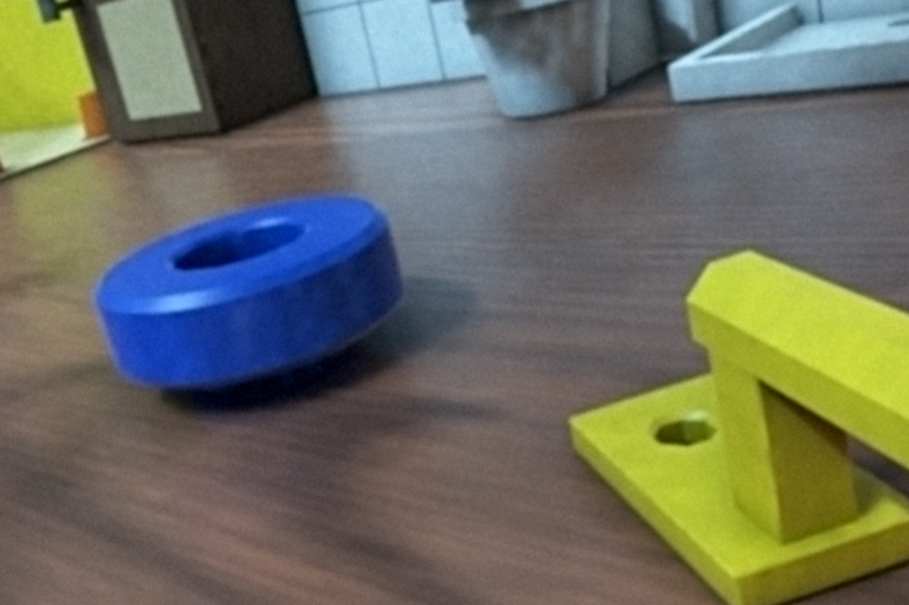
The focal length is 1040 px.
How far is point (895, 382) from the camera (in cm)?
8.2
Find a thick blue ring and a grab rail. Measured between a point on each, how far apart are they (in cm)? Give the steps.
Thick blue ring: pixel (212, 322), depth ~ 17.9 cm
Grab rail: pixel (781, 462), depth ~ 10.6 cm
Offset across the image ~ 6.5 cm
Depth offset = 17.9 - 10.6 = 7.3 cm
Straight-line distance = sqrt(offset across the image**2 + depth offset**2) = sqrt(6.5**2 + 7.3**2) = 9.8 cm
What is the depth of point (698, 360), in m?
0.164
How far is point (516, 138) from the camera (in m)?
0.354
